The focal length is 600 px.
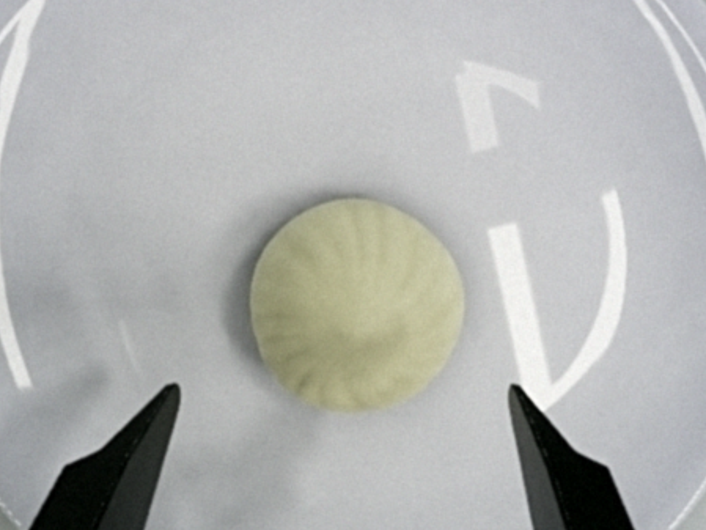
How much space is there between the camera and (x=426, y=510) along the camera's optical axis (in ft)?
0.812

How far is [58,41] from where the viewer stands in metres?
0.214

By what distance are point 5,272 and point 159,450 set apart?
128 millimetres

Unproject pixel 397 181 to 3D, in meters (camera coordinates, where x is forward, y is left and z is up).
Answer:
(0.227, -0.017, 0.032)

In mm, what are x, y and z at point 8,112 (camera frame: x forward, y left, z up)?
(218, 123, 55)

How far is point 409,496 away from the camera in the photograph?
247 millimetres

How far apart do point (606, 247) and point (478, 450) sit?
0.316ft

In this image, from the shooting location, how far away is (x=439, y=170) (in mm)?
226

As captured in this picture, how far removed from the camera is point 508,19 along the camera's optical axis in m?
0.215

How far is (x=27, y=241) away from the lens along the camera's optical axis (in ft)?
0.758

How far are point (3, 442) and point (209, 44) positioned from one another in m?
0.170

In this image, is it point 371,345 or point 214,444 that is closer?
point 371,345

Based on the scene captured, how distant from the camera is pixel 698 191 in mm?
215

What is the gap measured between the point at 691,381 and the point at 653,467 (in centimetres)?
3.7

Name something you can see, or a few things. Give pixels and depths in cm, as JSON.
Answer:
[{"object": "steamed baozi", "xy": [381, 291], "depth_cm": 18.6}]

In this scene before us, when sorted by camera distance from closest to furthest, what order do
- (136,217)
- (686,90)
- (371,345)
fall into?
(371,345) < (686,90) < (136,217)

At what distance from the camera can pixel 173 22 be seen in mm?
219
